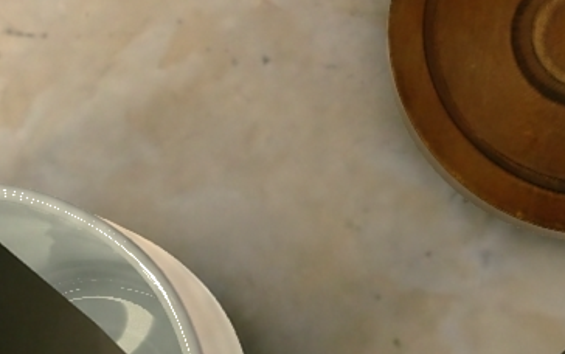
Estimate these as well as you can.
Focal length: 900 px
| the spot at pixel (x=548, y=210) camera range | 231 millimeters. |
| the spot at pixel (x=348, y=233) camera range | 246 millimeters. |
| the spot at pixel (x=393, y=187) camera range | 248 millimeters. |
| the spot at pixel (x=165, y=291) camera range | 157 millimeters. |
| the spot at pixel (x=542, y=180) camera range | 235 millimeters. |
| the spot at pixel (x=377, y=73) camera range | 254 millimeters. |
